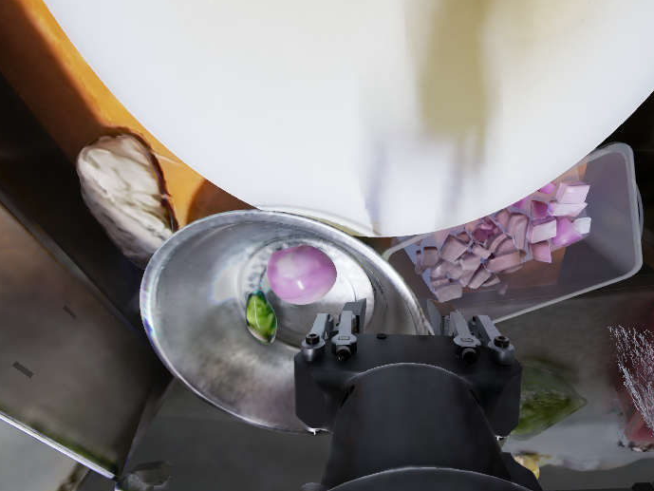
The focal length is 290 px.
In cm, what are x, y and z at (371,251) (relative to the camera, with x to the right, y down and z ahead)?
(4.7, 0.7, 25.7)

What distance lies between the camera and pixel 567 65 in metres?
0.165

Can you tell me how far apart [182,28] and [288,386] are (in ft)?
1.398

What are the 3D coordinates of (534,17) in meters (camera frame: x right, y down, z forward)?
(0.131, -0.140, 0.158)

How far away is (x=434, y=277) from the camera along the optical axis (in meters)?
0.382

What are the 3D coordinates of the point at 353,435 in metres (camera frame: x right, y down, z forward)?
(0.008, 0.046, 0.068)

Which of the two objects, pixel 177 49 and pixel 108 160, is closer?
pixel 177 49

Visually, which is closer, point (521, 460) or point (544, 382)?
point (544, 382)

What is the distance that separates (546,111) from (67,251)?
53.9 centimetres

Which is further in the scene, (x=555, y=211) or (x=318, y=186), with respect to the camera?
(x=555, y=211)

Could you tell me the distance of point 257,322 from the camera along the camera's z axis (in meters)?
0.400

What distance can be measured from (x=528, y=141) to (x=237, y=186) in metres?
0.235

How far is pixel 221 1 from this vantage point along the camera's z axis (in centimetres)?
19.1

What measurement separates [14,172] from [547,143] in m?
0.540

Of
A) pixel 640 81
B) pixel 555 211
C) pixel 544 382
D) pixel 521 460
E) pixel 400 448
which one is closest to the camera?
pixel 400 448

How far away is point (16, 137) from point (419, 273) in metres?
0.499

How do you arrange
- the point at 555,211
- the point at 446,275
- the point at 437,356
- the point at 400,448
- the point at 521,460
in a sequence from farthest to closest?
the point at 521,460, the point at 446,275, the point at 555,211, the point at 437,356, the point at 400,448

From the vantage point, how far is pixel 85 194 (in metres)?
0.346

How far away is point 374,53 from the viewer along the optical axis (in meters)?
0.187

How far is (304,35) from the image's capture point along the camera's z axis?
0.191m

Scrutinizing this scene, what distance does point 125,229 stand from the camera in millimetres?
367

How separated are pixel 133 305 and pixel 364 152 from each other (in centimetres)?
44.4

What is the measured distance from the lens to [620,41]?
153 mm
